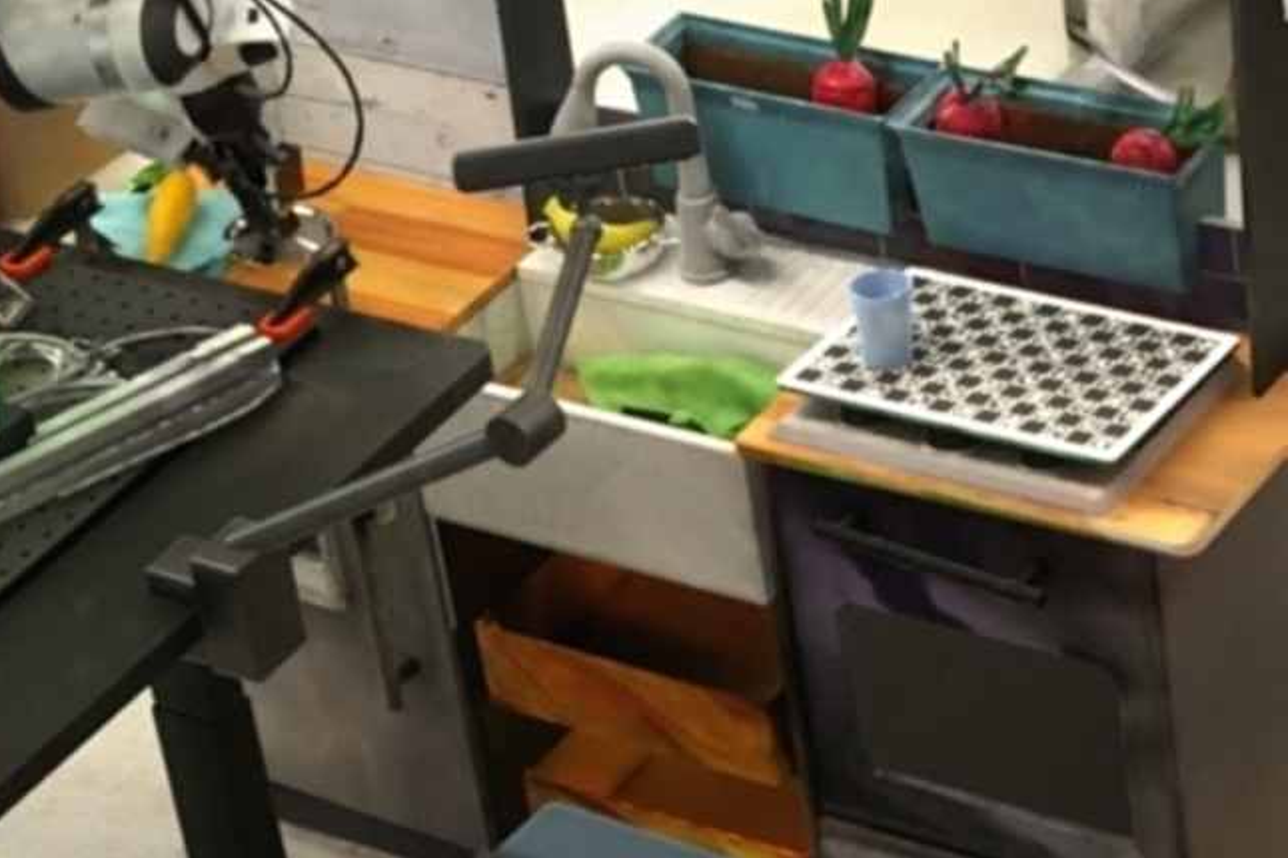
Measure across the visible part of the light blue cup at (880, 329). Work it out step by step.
Real size ≈ 7.9 cm
Edges: (880, 269), (880, 371)
Apparent size = 371 − 269 = 102 px
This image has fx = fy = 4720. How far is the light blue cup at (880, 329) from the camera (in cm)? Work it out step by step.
Distance from the camera = focal length × real size ÷ apparent size = 4720 × 7.9 ÷ 102 = 365.6 cm
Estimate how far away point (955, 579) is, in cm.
358.9
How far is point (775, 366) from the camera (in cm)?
385.3
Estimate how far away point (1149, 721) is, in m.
3.607
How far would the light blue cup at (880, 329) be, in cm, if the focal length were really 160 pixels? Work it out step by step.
Distance from the camera = focal length × real size ÷ apparent size = 160 × 7.9 ÷ 102 = 12.4 cm
